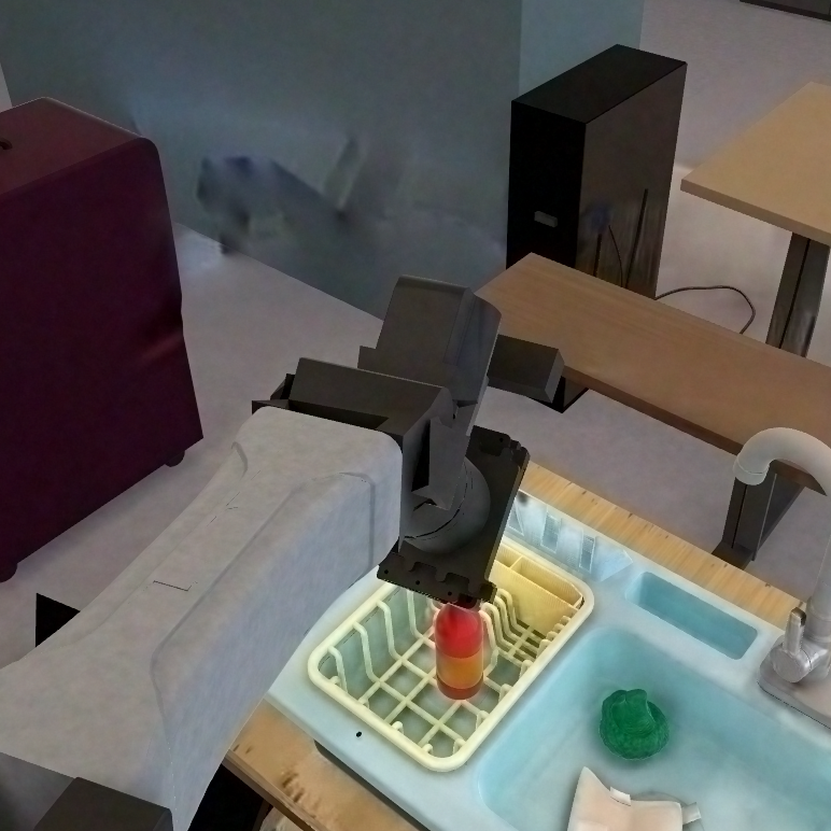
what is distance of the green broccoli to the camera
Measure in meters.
0.705
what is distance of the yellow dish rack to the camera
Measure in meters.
0.771
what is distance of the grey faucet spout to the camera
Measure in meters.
0.665
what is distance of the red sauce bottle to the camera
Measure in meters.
0.689
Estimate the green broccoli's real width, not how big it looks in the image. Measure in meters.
0.047
